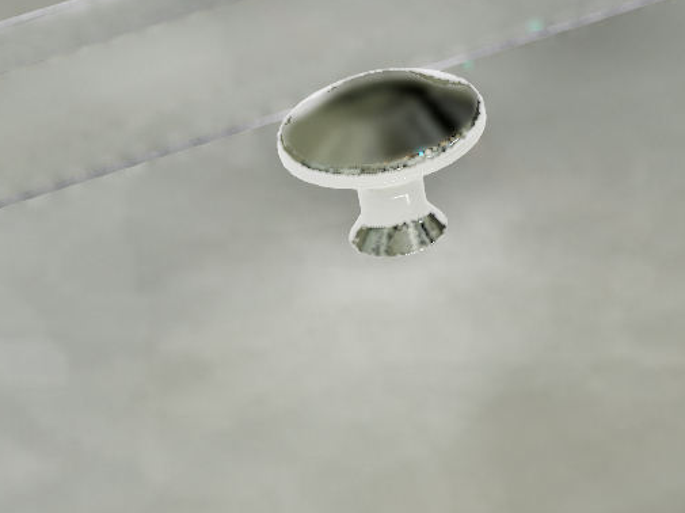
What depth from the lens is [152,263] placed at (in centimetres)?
26.5

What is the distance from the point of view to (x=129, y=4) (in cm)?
36.9

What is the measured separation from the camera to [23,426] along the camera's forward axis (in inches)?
9.14

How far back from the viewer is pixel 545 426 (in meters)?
0.214

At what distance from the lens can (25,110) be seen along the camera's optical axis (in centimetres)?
32.6

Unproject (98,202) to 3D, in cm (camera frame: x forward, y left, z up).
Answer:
(28.5, 4.2, 0.9)

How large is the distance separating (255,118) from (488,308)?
8.5cm

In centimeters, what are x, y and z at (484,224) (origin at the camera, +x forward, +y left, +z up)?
(25.8, -2.2, 0.5)

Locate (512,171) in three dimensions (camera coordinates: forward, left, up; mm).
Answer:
(270, -27, 14)

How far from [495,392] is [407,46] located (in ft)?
0.375

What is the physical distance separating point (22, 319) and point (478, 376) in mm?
76

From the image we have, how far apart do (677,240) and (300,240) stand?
0.190 feet

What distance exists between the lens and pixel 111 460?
222 mm

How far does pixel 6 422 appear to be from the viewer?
23.4 cm

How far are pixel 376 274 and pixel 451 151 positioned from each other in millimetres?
25

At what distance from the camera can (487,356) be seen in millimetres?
229

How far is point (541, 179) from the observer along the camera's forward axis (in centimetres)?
26.6
